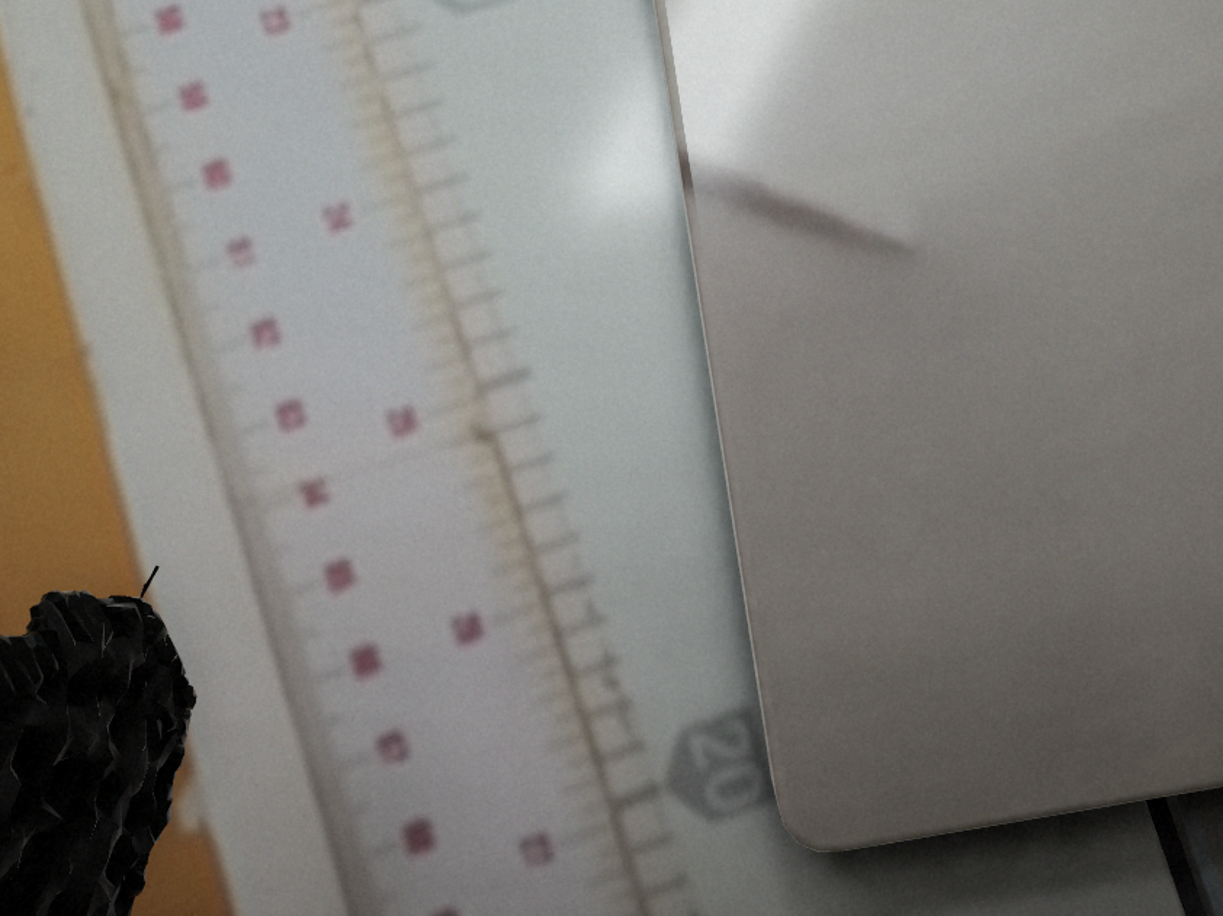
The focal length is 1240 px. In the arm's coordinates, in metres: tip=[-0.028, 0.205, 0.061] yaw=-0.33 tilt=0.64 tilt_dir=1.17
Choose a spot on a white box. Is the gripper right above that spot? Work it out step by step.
White box: pixel (969, 321)
Where the gripper would land: (719, 622)
Gap right in the picture ~ 0.026 m
Gap up in the picture ~ 0.033 m
Picture right, in the arm's axes = (cos(yaw), sin(yaw)) = (cos(-0.33), sin(-0.33)) = (0.946, -0.324)
Picture up, in the arm's axes = (-sin(yaw), cos(yaw)) = (0.324, 0.946)
Move = gap right * picture right + gap up * picture up = 0.026 * (0.946, -0.324) + 0.033 * (0.324, 0.946) = (0.035, 0.023) m
New position = tip + move = (-0.028, 0.205) + (0.035, 0.023) = (0.007, 0.228) m
Length of the move = sqrt(0.035**2 + 0.023**2) = 0.042 m
Lined up (within 0.02 m)? 0.042 >= 0.02, so no
